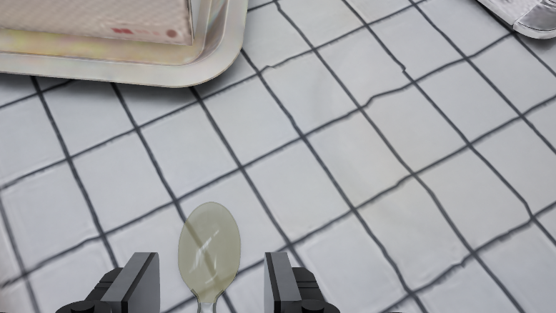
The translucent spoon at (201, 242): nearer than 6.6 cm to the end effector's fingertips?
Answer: No.
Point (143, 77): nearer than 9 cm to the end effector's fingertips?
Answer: No.
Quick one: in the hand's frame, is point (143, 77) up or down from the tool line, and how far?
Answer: Up by 6.6 cm.
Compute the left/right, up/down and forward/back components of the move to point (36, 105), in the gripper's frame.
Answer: Left by 10.6 cm, up by 5.1 cm, forward by 12.9 cm.
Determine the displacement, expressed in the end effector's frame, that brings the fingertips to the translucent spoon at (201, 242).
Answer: Left by 1.0 cm, down by 1.3 cm, forward by 8.2 cm.
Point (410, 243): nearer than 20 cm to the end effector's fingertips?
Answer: Yes.
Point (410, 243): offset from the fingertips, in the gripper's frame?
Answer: Right by 9.1 cm, down by 1.5 cm, forward by 8.7 cm.
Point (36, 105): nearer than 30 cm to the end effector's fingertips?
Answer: Yes.
